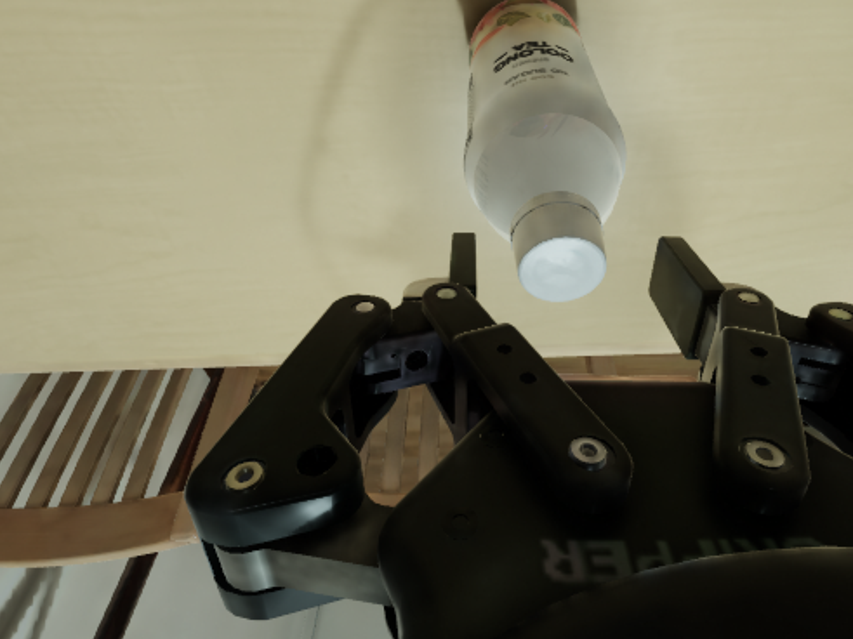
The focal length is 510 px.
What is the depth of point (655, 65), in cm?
32.6
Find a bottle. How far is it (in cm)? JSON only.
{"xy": [527, 143], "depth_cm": 18.3}
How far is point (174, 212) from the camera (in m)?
0.405
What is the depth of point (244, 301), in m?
0.473
